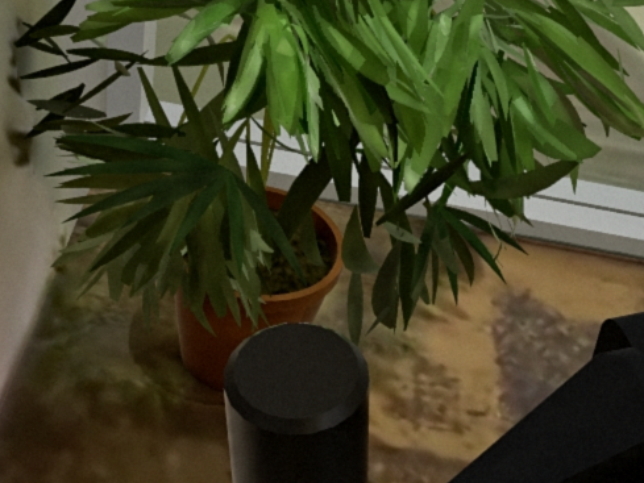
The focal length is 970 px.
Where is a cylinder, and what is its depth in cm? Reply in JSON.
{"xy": [296, 398], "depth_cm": 10.2}
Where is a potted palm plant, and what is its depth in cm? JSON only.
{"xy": [217, 284], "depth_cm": 77.3}
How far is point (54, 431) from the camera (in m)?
1.110
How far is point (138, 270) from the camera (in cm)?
74.0
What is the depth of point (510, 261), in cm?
147.8
